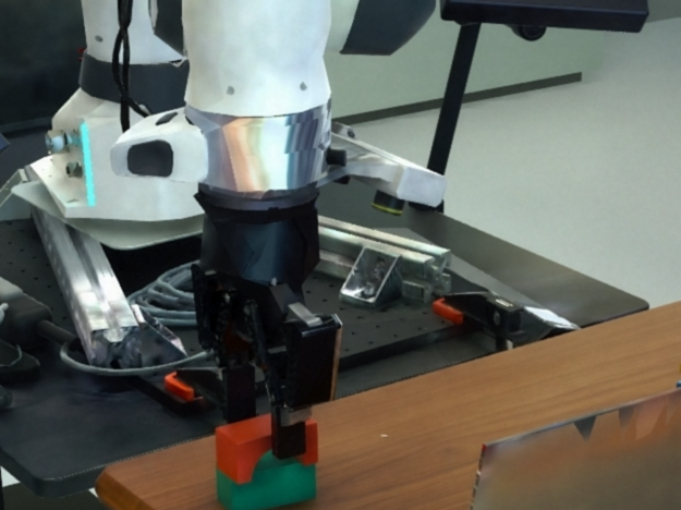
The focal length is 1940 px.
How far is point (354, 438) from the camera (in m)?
1.362
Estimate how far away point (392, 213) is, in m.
1.196
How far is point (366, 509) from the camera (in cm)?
126.1
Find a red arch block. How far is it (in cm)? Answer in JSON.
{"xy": [239, 460], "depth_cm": 122.7}
